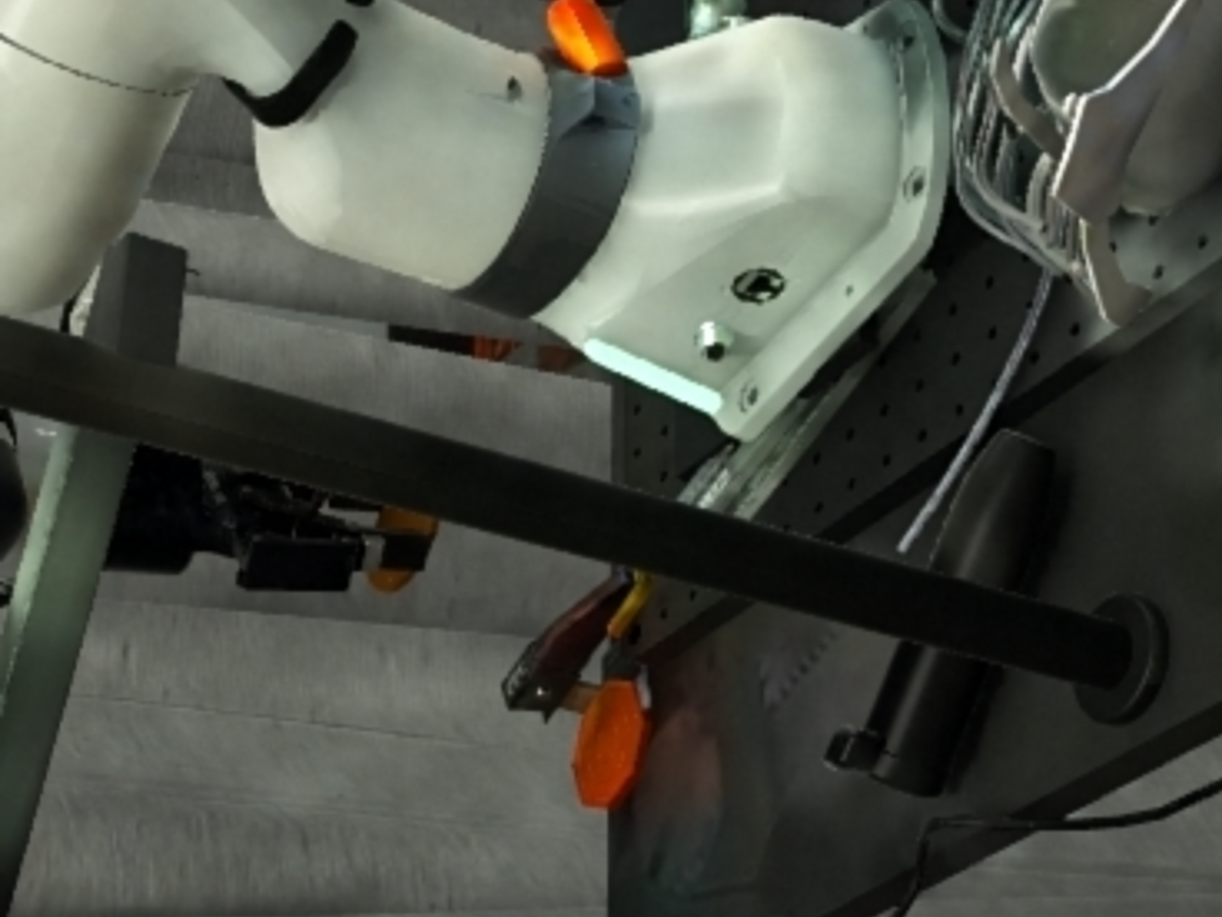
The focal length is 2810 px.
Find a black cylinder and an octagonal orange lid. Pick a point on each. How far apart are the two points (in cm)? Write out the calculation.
Black cylinder: at (918, 765), depth ≈ 112.4 cm
Octagonal orange lid: at (596, 779), depth ≈ 138.6 cm
Offset in the image plane ≈ 15.8 cm
Depth offset = 138.6 − 112.4 = 26.2 cm
Total distance = √(offset in the image plane² + depth offset²) = √(15.8² + 26.2²) = 30.6 cm
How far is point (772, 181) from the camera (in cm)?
118.8
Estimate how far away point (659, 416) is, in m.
1.41
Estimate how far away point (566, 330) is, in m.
1.25
